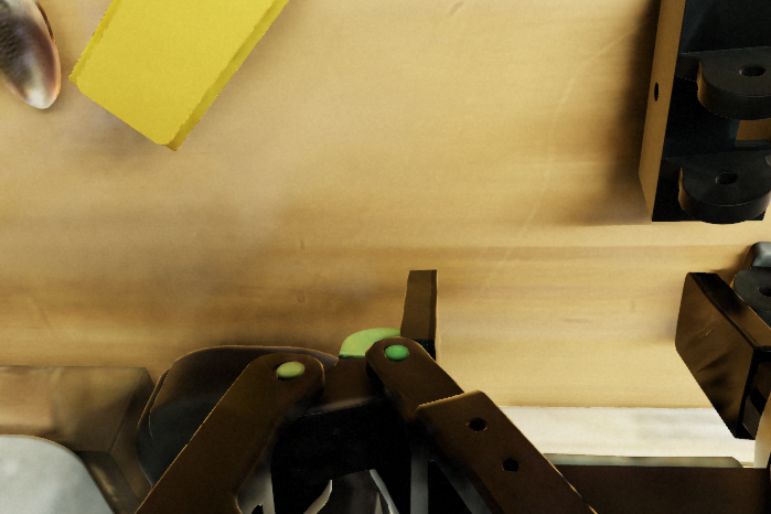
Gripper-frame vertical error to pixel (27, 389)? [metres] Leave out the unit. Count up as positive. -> -0.115
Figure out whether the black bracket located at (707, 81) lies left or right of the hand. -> right
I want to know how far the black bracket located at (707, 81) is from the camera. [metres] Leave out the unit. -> 0.171
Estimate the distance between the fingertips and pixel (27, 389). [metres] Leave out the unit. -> 0.287
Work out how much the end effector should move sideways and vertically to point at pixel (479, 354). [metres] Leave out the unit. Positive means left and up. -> (0.009, -0.090)
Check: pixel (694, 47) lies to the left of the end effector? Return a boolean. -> false
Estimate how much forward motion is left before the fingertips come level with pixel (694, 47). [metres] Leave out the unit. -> 0.040
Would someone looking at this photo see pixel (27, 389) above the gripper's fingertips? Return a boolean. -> false
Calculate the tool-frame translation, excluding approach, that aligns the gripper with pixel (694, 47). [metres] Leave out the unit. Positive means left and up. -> (-0.041, 0.057)
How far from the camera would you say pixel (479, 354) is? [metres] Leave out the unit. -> 0.315
